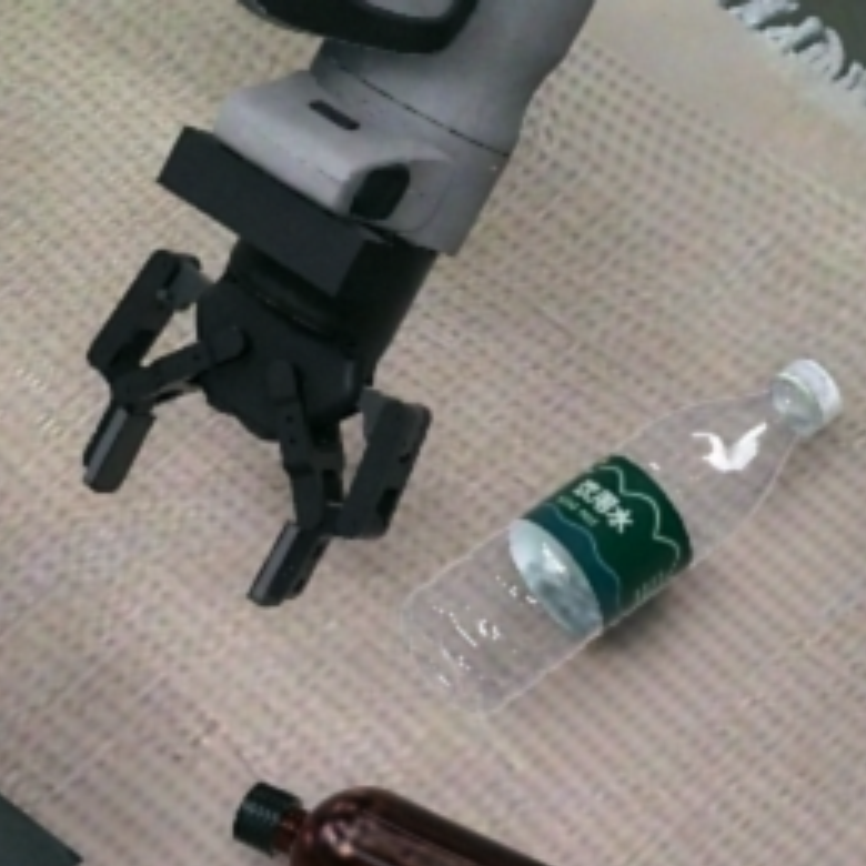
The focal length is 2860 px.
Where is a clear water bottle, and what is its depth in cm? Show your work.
Location: (474, 651)
Edge pixels: (422, 675), (810, 393)
Apparent size = √((810 − 422)² + (675 − 393)²) = 480 px
Physical size ≈ 21.8 cm
Distance = focal length × physical size ÷ apparent size = 2860 × 21.8 ÷ 480 = 129.9 cm
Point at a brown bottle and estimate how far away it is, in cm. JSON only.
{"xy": [368, 861], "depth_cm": 113.6}
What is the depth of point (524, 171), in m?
1.403
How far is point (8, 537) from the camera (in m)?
1.296
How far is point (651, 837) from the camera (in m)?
1.214
